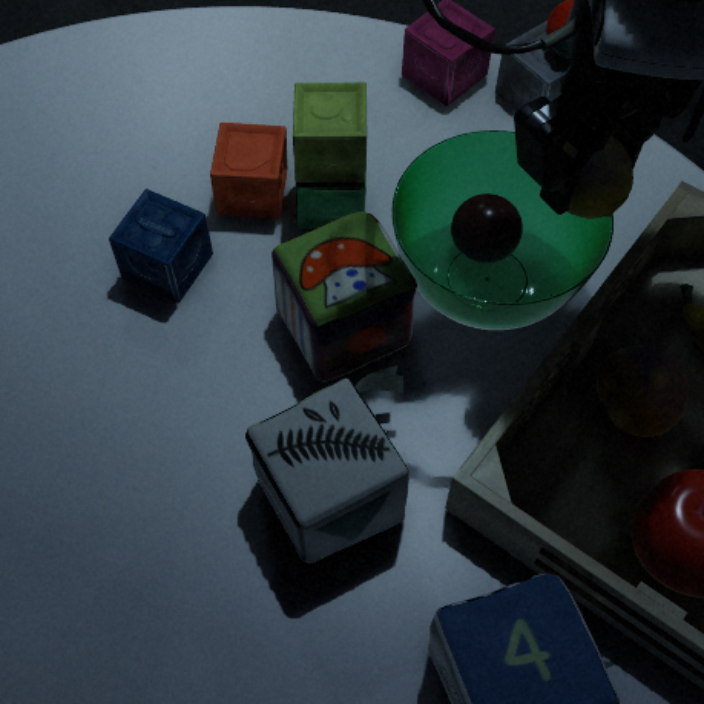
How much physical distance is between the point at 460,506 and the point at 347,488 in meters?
0.10

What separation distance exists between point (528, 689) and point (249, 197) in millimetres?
422

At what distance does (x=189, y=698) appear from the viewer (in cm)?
66.1

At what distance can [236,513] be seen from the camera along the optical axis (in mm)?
721

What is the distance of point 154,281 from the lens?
799 mm

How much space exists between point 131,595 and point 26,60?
51.3cm

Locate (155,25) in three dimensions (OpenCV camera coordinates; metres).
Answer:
(-0.183, -0.304, 0.952)

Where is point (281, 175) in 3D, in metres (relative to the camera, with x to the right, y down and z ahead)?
(-0.058, -0.142, 0.836)

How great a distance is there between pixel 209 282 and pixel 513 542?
0.30 m

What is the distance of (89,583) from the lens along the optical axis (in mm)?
695

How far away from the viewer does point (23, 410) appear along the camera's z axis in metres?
0.76

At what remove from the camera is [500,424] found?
2.292ft

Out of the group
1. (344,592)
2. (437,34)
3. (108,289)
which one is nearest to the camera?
(344,592)

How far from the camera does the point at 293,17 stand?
958mm

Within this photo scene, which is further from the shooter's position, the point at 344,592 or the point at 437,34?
the point at 437,34

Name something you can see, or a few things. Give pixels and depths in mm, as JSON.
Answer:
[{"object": "light green cube", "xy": [318, 118], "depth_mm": 761}, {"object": "mushroom toy cube", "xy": [336, 290], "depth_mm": 713}]

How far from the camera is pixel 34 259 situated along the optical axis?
82.2 centimetres

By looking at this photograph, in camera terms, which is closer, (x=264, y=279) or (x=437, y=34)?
(x=264, y=279)
